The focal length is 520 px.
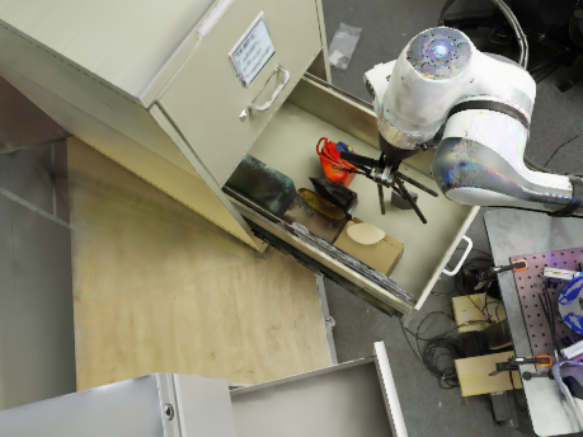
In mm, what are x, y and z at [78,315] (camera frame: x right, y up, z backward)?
(-562, -257, -1410)

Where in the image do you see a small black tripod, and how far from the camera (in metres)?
[400, 184], 0.948 metres

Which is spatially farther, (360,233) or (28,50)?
(360,233)

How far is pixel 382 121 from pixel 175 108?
0.285m

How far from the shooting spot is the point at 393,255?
107.0 cm

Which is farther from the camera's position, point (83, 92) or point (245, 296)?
point (245, 296)

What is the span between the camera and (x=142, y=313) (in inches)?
54.58

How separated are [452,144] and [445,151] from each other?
0.012 metres

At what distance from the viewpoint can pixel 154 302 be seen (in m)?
1.390

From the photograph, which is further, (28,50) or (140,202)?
(140,202)

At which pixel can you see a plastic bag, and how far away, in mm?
(352, 34), 2620 mm

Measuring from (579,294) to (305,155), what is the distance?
0.742m

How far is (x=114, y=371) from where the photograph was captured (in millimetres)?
1349

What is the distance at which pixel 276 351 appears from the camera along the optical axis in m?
1.305

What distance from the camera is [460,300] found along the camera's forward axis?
203.0 cm

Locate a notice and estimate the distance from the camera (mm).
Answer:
[252,62], 831 mm

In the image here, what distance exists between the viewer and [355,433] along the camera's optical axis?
116.3 cm

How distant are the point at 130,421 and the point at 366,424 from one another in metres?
0.683

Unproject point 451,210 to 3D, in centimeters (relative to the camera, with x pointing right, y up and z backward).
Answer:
(37.2, 1.9, -119.8)

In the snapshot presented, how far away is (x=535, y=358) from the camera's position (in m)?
1.276
